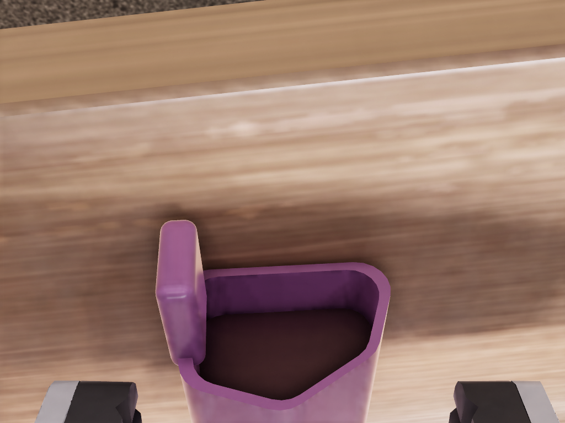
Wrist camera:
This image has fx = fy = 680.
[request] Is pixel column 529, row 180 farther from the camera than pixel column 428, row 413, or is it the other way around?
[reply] Pixel column 428, row 413.
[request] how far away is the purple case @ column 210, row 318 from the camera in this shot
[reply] Approx. 13.3 cm.
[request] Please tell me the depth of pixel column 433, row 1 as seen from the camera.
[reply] Approx. 10.9 cm.
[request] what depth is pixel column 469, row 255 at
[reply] Approx. 12.9 cm.
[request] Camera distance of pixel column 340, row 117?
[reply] Approx. 10.2 cm.
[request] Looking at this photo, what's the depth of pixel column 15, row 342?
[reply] Approx. 14.2 cm.
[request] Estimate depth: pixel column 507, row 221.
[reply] Approx. 12.2 cm.
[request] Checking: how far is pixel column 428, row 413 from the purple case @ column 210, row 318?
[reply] Approx. 7.5 cm.
